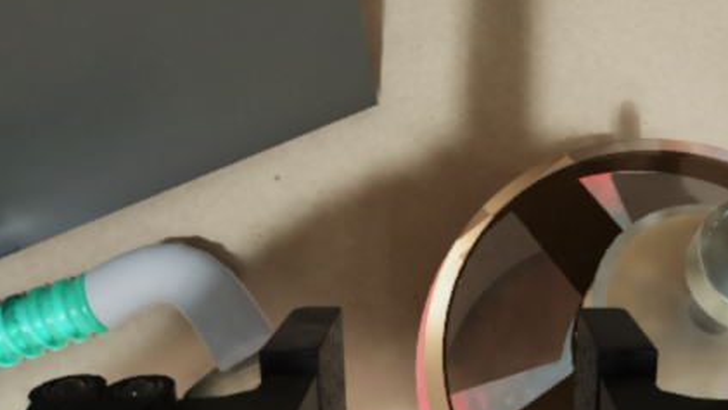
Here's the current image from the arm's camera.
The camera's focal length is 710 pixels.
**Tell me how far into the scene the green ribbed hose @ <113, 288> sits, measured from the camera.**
Its depth is about 276 mm.

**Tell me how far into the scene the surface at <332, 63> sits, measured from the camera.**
295 mm or so.

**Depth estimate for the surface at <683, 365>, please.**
Maybe 148 mm.

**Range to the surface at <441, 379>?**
Maybe 186 mm.

